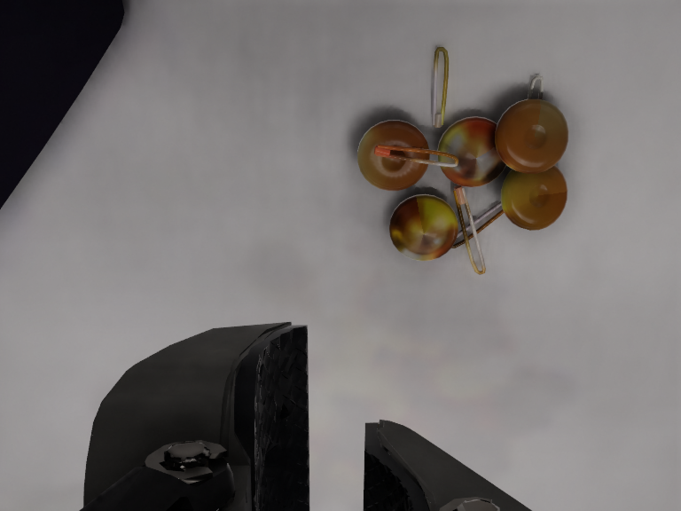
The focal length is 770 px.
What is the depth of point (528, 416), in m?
0.254
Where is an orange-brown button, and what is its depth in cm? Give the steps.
Pixel: (381, 172)
Edges: (393, 119), (393, 190)
Span in the image = 190 - 119 = 71 px
Actual span ≈ 1.9 cm
Depth = focal length × actual span / span in the image = 770 × 1.9 / 71 = 20.6 cm
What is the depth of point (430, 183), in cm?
21.9
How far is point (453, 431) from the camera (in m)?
0.257
